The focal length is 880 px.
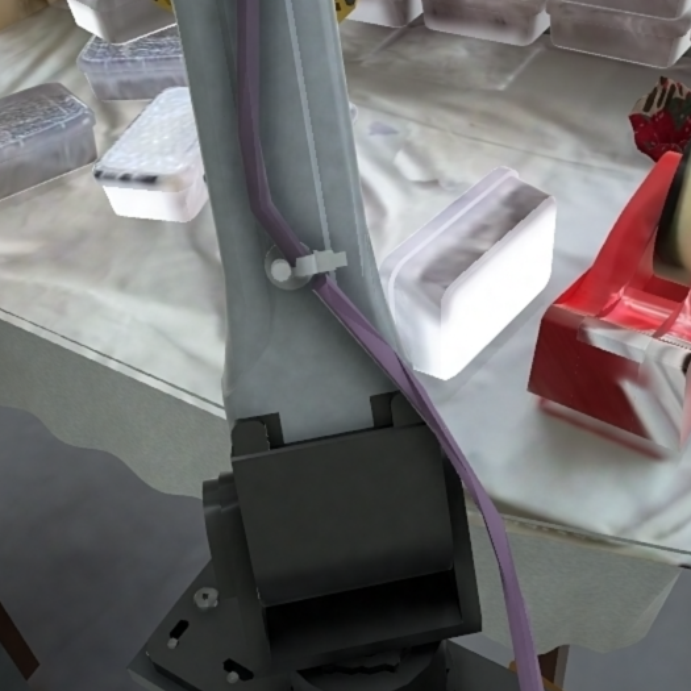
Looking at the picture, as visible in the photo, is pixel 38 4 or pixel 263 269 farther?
pixel 38 4

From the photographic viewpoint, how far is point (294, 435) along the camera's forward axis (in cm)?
28.1

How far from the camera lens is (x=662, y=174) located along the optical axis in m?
0.546

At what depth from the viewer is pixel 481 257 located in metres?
0.500

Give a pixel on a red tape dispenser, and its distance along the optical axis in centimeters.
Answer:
(681, 350), 44.3 centimeters

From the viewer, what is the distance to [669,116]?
27.35 inches

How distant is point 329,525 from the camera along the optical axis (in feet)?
0.937

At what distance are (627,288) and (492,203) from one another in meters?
0.094

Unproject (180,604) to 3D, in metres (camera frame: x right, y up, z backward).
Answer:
(-0.075, -0.119, -0.411)

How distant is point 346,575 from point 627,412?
24.5 centimetres

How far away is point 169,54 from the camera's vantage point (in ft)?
2.633

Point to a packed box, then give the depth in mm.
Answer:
(445, 294), 484 mm

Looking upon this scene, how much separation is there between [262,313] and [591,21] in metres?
0.659

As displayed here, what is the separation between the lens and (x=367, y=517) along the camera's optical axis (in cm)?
28.6

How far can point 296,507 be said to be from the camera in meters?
0.283

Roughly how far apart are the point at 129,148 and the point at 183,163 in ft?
0.181

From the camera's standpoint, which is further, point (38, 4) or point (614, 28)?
point (38, 4)

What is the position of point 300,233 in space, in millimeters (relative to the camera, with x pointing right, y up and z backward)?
(-13, 34, -264)

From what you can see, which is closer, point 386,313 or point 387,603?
point 386,313
